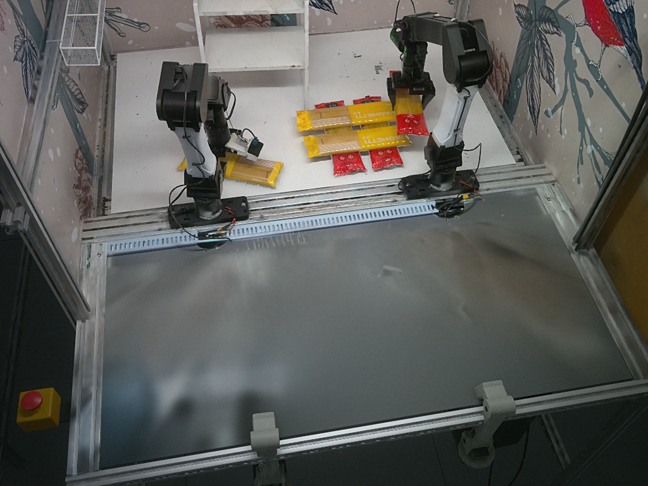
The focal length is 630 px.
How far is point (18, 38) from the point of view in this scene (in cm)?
129.3

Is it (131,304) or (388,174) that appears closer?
(131,304)

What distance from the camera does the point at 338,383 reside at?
132.8 centimetres

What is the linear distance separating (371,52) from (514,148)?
574 mm

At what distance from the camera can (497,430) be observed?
6.216 ft

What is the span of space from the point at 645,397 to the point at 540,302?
294 mm

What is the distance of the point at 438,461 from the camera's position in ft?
6.58

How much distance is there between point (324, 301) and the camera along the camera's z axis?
1456 mm

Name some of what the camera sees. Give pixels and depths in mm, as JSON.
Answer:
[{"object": "white shelf", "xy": [285, 45], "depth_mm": 1800}, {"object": "white wire basket", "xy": [99, 46], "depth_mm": 1509}, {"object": "red pasta bag", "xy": [390, 154], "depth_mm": 1719}]

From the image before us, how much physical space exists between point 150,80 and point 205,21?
268 millimetres

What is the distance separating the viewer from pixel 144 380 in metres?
1.33

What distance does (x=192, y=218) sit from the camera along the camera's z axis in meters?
1.57

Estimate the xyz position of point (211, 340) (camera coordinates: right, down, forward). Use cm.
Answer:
(-25.0, 21.7, 138.8)

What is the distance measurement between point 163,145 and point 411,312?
85.2 centimetres

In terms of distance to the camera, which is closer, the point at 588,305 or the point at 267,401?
the point at 267,401

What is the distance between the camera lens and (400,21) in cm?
163.8

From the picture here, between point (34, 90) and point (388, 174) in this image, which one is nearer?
point (34, 90)

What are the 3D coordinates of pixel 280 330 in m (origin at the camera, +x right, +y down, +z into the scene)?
(-0.097, 0.197, 1.406)
